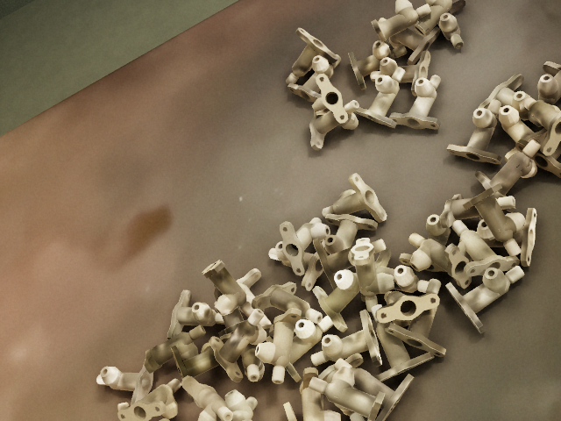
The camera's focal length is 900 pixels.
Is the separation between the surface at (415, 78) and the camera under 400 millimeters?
no

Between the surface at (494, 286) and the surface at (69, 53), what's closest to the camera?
the surface at (494, 286)

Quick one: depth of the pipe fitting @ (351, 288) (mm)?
~687 millimeters

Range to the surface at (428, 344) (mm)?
~640 millimeters

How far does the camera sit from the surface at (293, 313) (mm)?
~677 millimeters

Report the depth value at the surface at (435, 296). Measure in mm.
~644 millimeters

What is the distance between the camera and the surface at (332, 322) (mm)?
~691 millimeters

